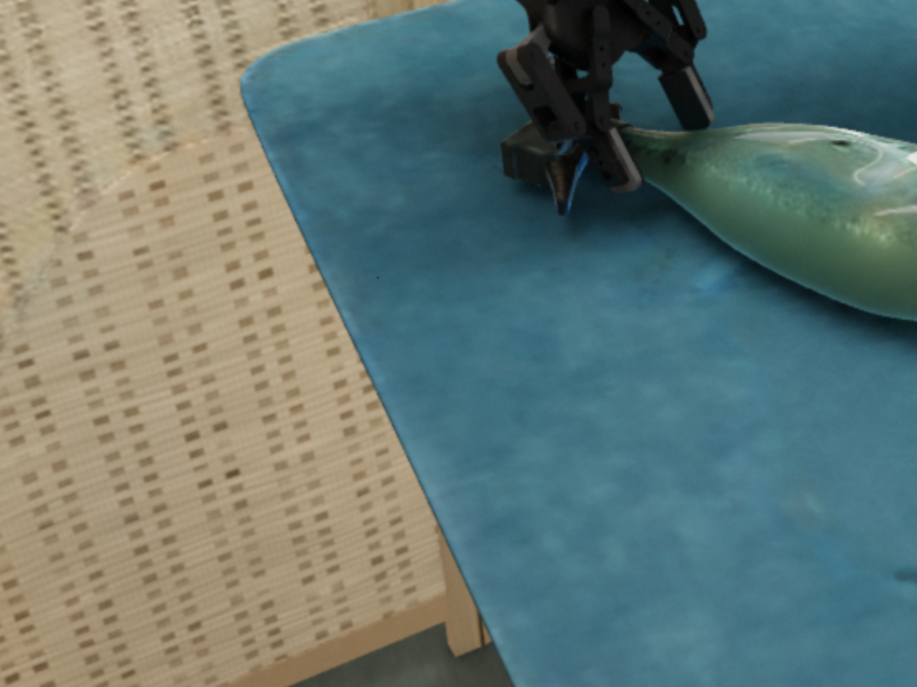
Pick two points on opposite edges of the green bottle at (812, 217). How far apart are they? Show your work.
Physical size: about 8.5 cm
Opposite edges: (796, 283), (835, 128)
Size in the image = sqrt((835 - 796)^2 + (283 - 128)^2) = 160 px
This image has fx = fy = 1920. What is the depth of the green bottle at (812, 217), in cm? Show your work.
Depth = focal length * physical size / size in the image = 1920 * 8.5 / 160 = 102.0 cm
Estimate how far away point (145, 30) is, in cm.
134.1
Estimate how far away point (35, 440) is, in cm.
146.1
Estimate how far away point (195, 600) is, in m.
1.614
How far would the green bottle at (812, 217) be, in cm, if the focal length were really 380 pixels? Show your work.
Depth = focal length * physical size / size in the image = 380 * 8.5 / 160 = 20.2 cm
